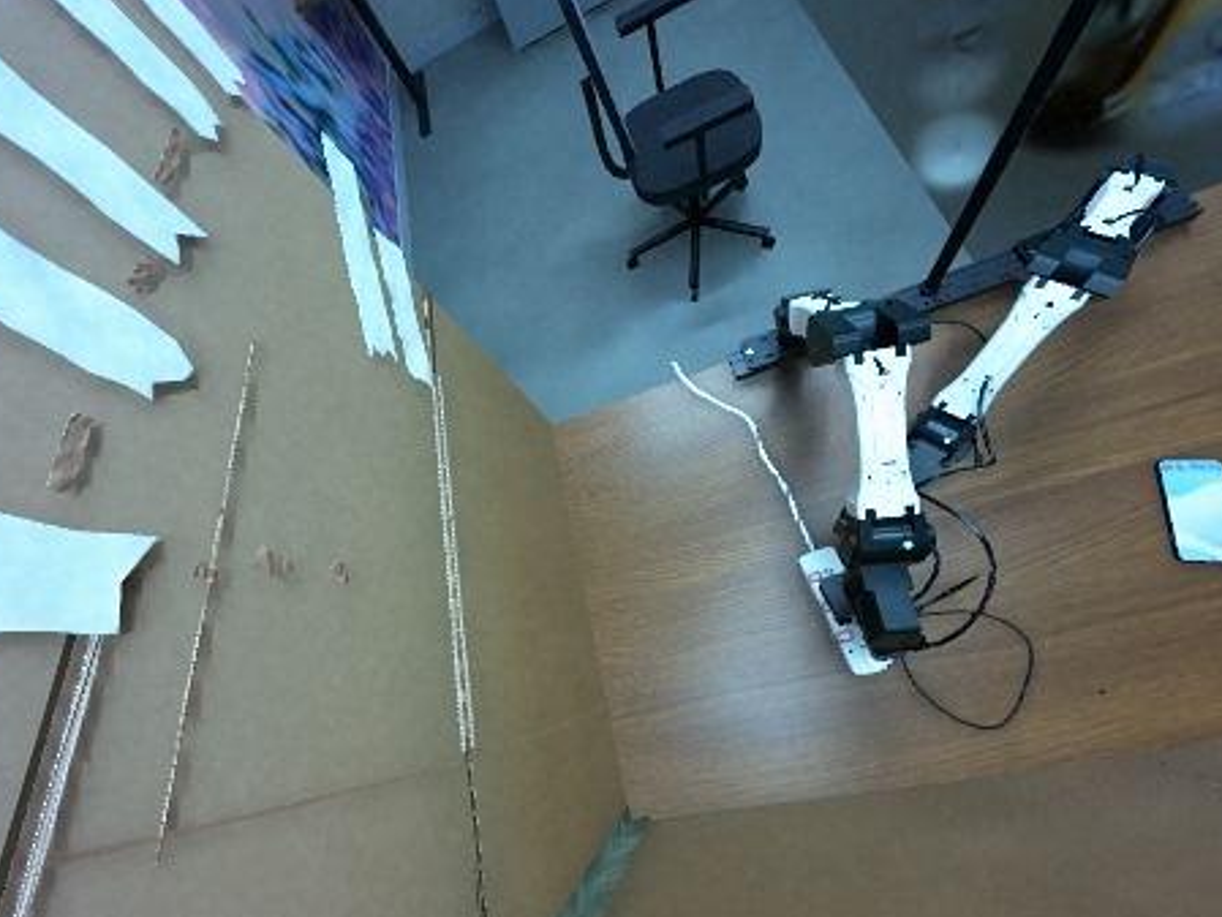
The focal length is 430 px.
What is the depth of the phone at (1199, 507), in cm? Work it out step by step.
Actual span ≈ 15.6 cm
Endpoints: (1189, 460), (1212, 562)
Span in pixels = √((1212 - 1189)² + (562 - 460)²) = 105 px
Distance = focal length × actual span / span in pixels = 430 × 15.6 / 105 = 63.9 cm
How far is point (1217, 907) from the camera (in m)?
0.34
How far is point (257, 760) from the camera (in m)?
0.25
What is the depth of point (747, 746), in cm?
73.2
